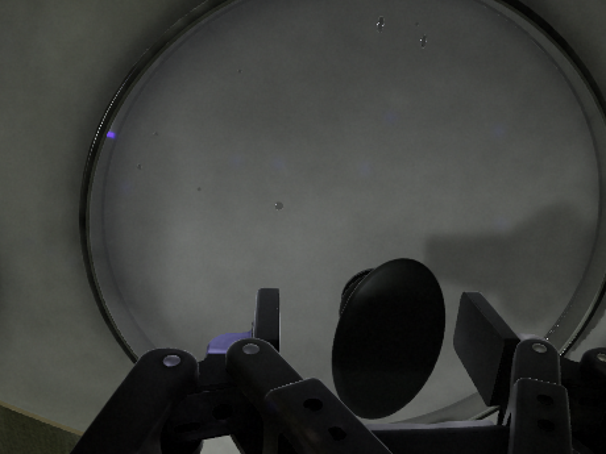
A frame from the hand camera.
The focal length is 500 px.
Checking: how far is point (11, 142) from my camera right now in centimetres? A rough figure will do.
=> ~18 centimeters
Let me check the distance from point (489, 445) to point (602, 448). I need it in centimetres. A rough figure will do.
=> ~5 centimeters
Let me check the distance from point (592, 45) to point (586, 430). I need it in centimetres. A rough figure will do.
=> ~14 centimeters
